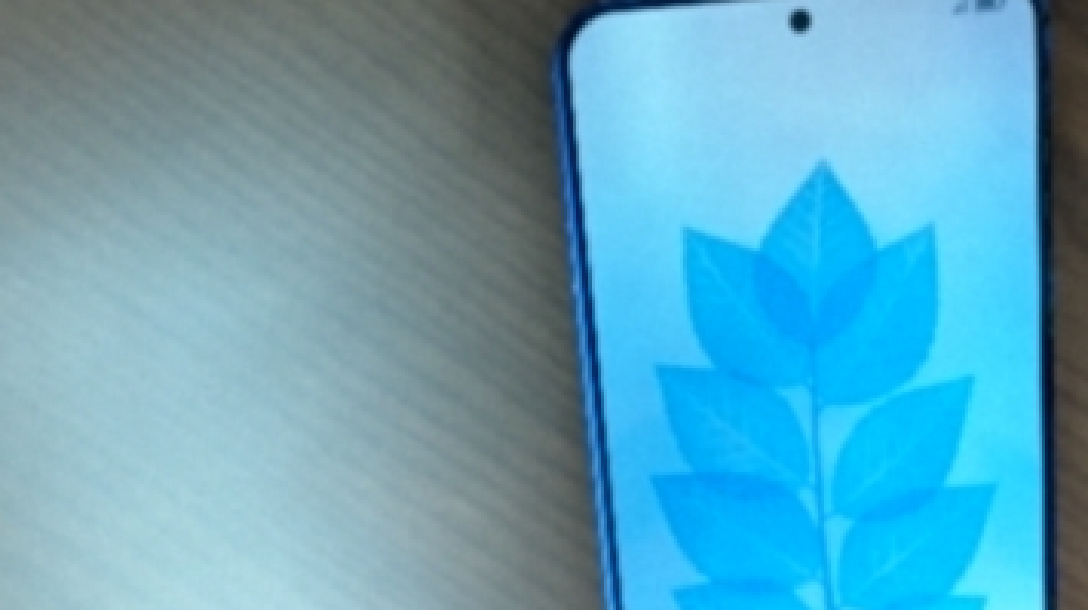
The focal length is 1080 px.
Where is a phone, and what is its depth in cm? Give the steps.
Location: (878, 188)
Edges: (592, 458), (1054, 412)
Size in the image = sqrt((1054 - 592)^2 + (458 - 412)^2) = 464 px
True size ≈ 7.6 cm
Distance from the camera = focal length * true size / size in the image = 1080 * 7.6 / 464 = 17.7 cm
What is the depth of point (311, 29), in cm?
17.1
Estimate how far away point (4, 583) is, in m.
0.19
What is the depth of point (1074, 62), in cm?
17.6
